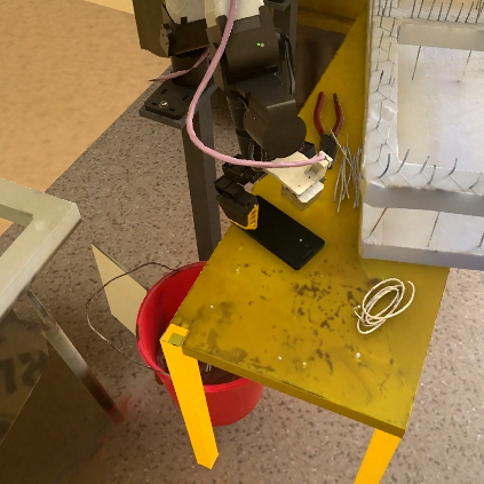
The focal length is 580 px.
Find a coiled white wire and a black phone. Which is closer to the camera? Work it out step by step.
Coiled white wire: pixel (360, 317), depth ~ 77.6 cm
Black phone: pixel (296, 248), depth ~ 86.3 cm
Depths: 77.6 < 86.3
Answer: coiled white wire
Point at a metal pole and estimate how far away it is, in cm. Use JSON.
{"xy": [89, 382], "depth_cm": 103.3}
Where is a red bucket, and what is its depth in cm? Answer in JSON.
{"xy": [169, 292], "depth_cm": 115.1}
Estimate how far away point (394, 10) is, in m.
1.026
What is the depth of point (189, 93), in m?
0.961
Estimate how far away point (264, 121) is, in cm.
65.9
